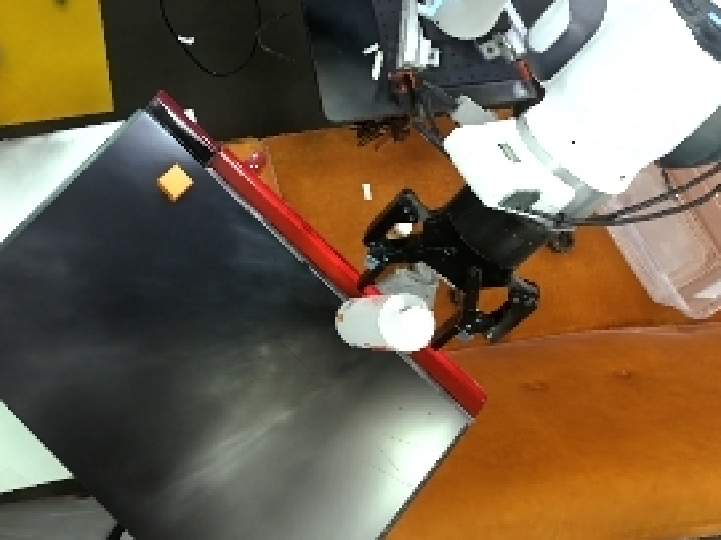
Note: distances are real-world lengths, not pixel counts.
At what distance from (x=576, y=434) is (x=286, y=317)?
0.875 meters

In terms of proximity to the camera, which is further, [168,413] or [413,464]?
[413,464]

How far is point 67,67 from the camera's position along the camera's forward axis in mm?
2084

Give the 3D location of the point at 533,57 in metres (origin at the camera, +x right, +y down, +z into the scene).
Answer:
(0.132, -0.172, 0.646)

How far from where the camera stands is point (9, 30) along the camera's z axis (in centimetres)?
204.2

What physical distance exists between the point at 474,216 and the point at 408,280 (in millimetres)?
1126

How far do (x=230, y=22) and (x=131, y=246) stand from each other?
1.623m

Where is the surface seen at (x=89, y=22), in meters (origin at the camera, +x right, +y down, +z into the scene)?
(-0.792, -0.720, 2.114)

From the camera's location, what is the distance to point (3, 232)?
1017 mm

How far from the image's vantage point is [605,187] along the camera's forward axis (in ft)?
2.000

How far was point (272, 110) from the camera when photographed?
2.251m

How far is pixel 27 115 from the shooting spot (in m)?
2.039

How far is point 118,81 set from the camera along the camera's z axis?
2.125 meters

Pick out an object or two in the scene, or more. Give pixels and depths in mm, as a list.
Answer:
- white bottle (363, 323): 762 mm

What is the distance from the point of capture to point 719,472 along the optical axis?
5.105ft

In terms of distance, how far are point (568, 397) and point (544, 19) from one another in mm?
1095
